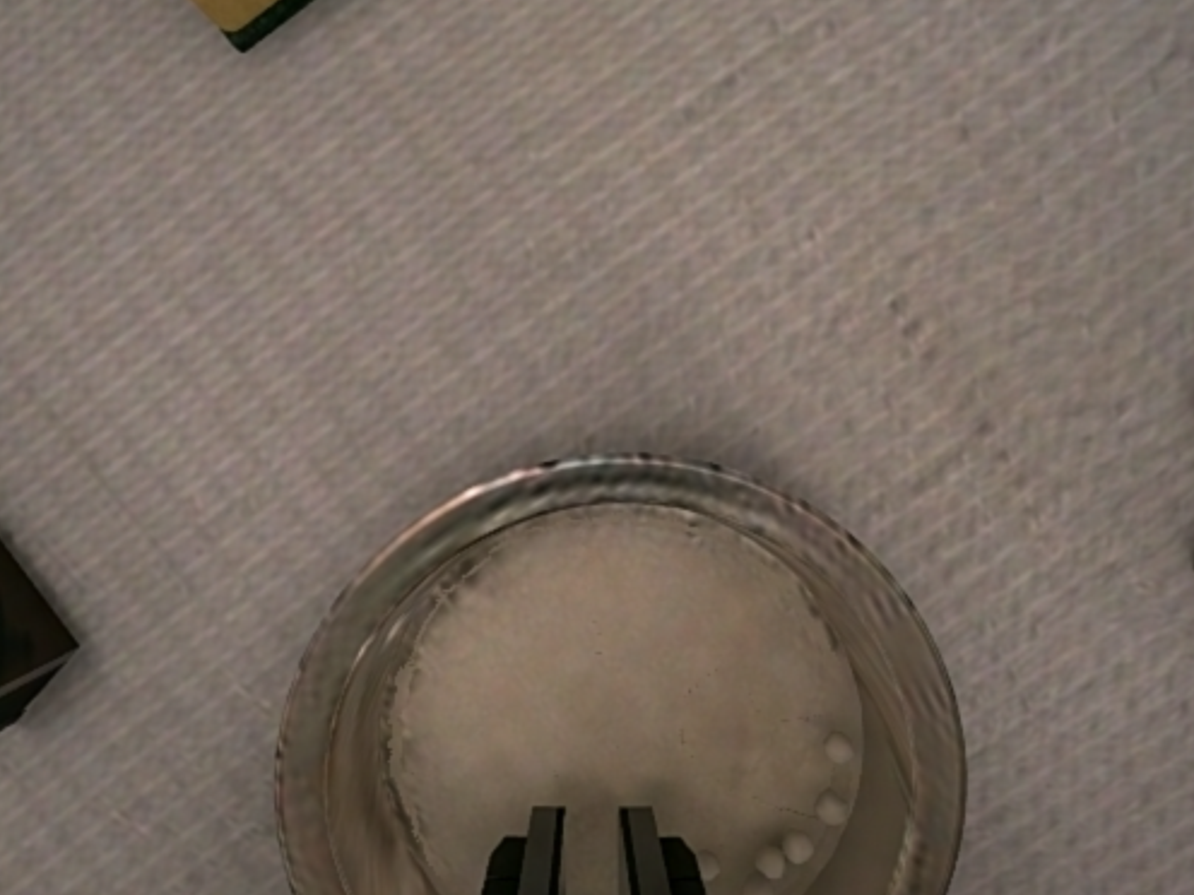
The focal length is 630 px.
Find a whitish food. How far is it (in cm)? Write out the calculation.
Position in the image: (617, 722)
Endpoints: (546, 754), (683, 735)
Apparent span = √((683 - 546)² + (754 - 735)²) = 138 px
Actual span ≈ 3.1 cm
Depth = focal length × actual span / apparent span = 630 × 3.1 / 138 = 14.2 cm
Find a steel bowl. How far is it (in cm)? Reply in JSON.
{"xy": [343, 725], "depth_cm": 12.6}
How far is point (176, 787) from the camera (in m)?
0.162
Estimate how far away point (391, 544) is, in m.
0.118
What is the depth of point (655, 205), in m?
0.155
